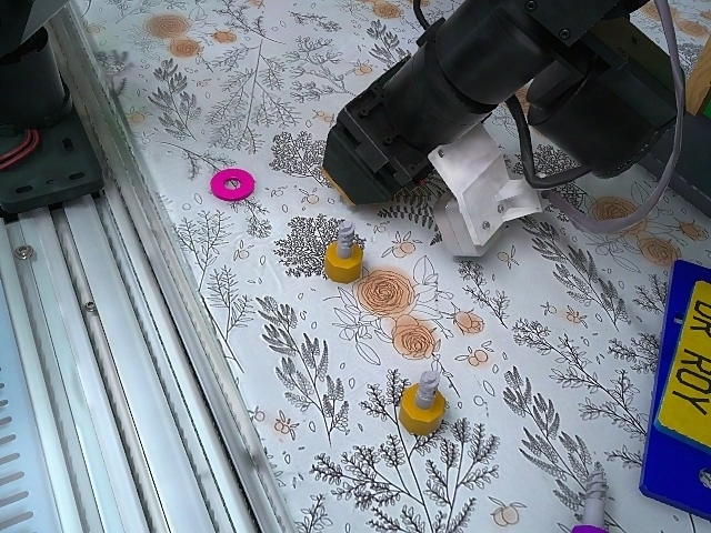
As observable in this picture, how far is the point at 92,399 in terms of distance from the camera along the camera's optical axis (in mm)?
411

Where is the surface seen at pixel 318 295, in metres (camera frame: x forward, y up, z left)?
(0.467, -0.019, 0.024)

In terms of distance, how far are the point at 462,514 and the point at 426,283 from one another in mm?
157

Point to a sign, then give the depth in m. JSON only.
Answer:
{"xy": [674, 471], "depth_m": 0.395}

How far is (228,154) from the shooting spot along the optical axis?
0.550 m

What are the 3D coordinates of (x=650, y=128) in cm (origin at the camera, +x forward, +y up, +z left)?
(38.8, 7.5, -16.0)

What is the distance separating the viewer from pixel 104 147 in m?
0.567

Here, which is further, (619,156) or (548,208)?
(548,208)

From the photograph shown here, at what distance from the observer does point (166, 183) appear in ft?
1.723

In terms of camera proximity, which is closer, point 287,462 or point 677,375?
point 287,462

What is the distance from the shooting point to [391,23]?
68.9 cm

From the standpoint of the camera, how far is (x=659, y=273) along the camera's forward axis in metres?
0.501

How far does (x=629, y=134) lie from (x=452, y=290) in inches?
5.94

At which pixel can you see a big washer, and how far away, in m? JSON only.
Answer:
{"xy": [219, 181], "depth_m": 0.524}

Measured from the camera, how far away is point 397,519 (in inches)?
14.73

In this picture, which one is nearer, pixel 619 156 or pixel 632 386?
pixel 619 156

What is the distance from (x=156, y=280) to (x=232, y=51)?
0.832 ft

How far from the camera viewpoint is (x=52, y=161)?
0.510 m

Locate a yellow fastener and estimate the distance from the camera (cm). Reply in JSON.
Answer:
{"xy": [348, 252], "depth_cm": 46.1}

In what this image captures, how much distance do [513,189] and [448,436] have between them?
0.166 meters
